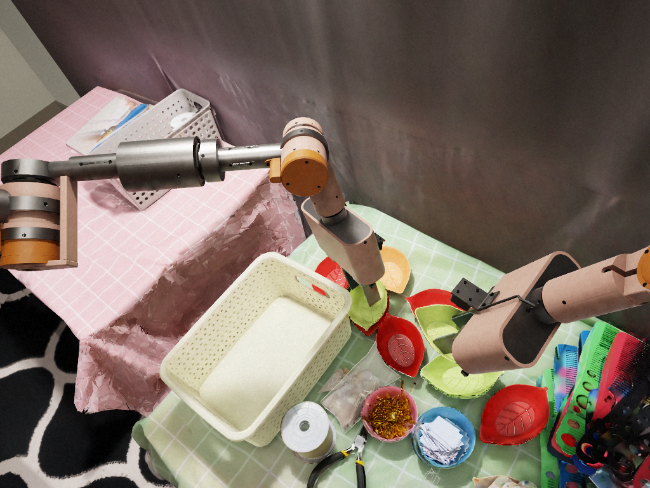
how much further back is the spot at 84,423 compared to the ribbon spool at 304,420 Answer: 58.1 cm.
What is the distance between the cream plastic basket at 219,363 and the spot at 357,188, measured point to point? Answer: 41.8 cm.
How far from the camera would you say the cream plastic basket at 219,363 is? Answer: 86.2 cm.
